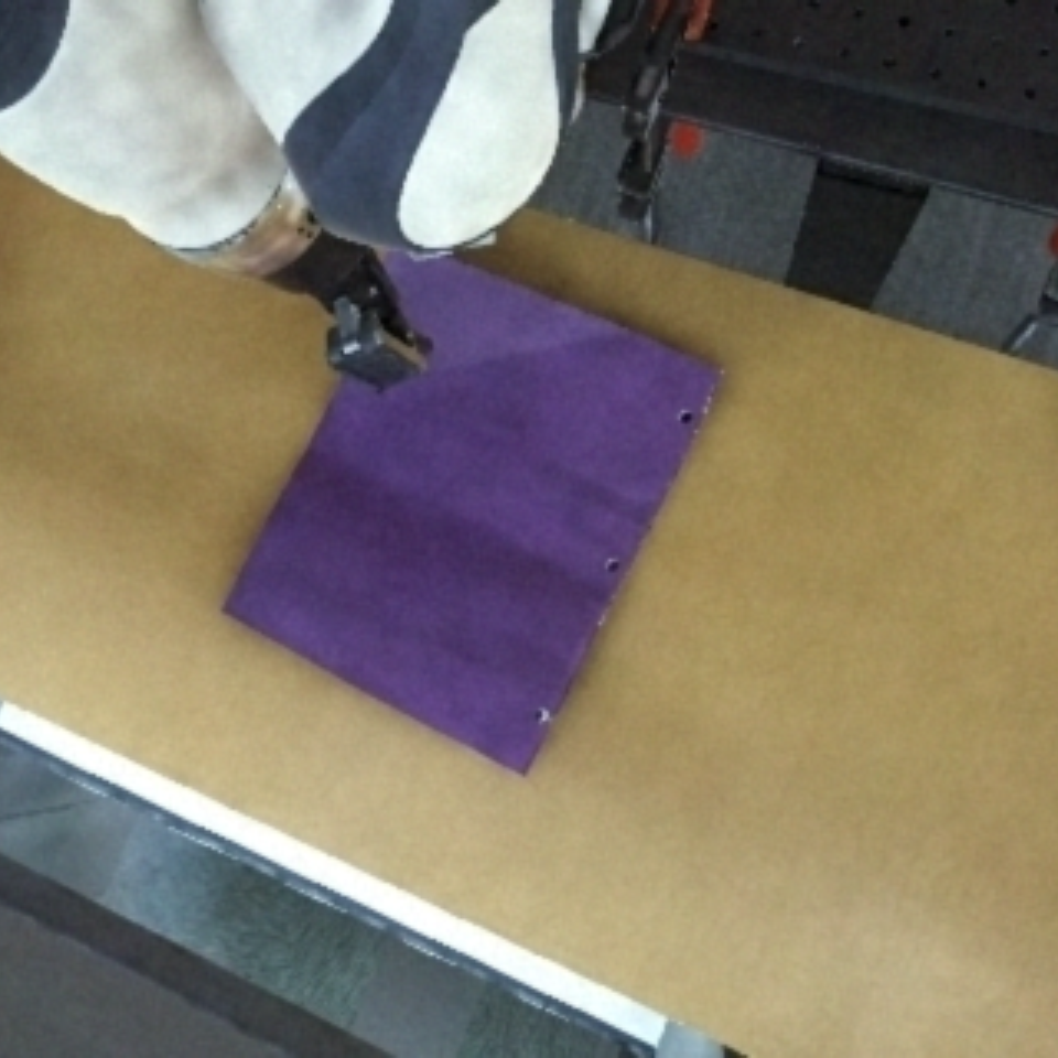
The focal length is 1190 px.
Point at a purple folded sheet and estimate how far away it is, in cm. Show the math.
Position in the image: (411, 583)
Edge pixels: (376, 697), (561, 301)
Size in the image = √((561 − 376)² + (697 − 301)²) = 437 px
Actual size ≈ 29.0 cm
Distance from the camera = focal length × actual size ÷ size in the image = 1190 × 29.0 ÷ 437 = 79.0 cm
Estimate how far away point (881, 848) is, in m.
0.720
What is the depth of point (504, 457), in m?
0.794
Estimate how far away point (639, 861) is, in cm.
74.9
